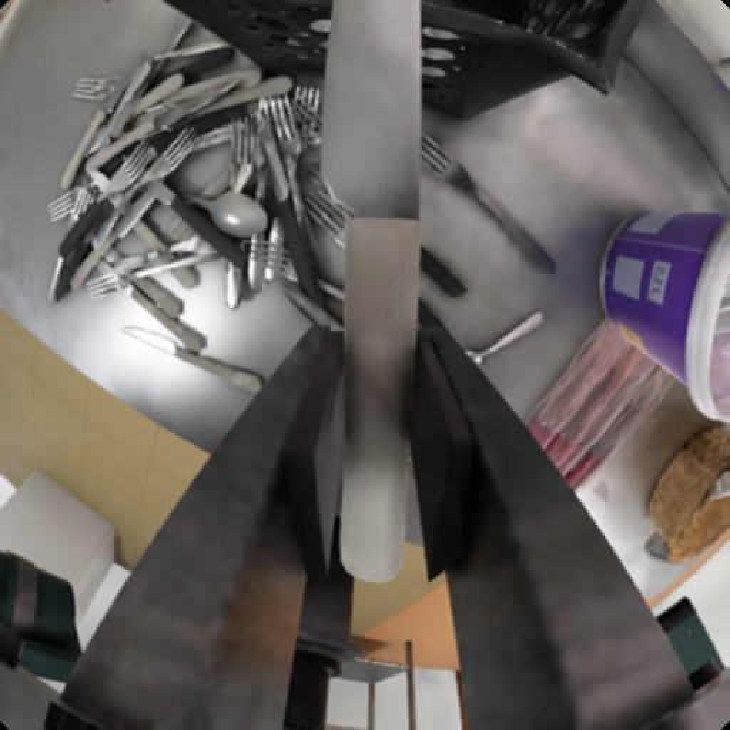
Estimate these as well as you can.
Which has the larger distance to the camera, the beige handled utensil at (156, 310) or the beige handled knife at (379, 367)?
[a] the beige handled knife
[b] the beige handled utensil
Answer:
b
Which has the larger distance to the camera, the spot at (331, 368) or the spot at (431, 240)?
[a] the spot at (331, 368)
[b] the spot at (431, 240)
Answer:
b
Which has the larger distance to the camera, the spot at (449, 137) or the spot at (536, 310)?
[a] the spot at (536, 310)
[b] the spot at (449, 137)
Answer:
a
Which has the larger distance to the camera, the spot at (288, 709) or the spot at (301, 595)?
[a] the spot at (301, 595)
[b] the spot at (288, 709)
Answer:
b
